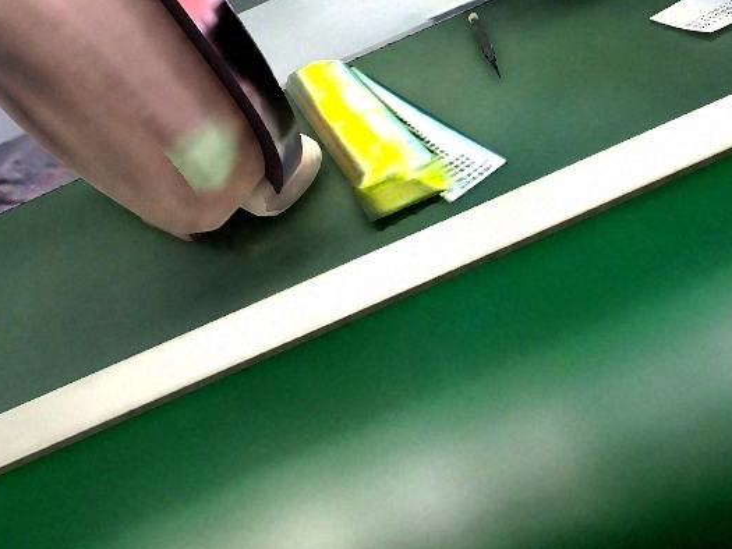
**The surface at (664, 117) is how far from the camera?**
41.9 centimetres.

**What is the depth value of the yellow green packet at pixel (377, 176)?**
44.2 centimetres.

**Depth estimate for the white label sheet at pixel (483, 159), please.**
43.5 centimetres.

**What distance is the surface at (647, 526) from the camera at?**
26.5 centimetres.

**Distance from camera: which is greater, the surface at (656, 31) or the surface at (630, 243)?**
The surface at (656, 31).

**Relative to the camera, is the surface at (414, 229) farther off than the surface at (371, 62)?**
Nope.

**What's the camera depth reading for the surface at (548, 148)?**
42.8 centimetres.

